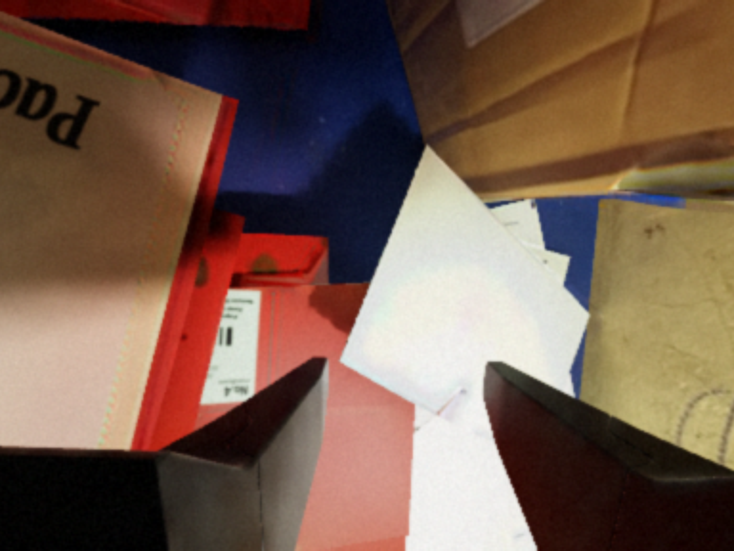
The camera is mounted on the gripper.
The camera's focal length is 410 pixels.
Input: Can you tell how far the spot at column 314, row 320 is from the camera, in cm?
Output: About 17.7 cm.
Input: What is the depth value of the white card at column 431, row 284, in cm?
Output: 18.1 cm, roughly.
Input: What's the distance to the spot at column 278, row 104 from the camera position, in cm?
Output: I'd say 21.5 cm.
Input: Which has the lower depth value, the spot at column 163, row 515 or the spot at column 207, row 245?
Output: The spot at column 163, row 515.
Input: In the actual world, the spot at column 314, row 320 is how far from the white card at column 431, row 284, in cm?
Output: 5.4 cm
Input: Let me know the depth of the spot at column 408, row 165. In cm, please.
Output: Approximately 24.5 cm.
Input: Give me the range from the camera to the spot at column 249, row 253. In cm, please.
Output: Maybe 17.8 cm.
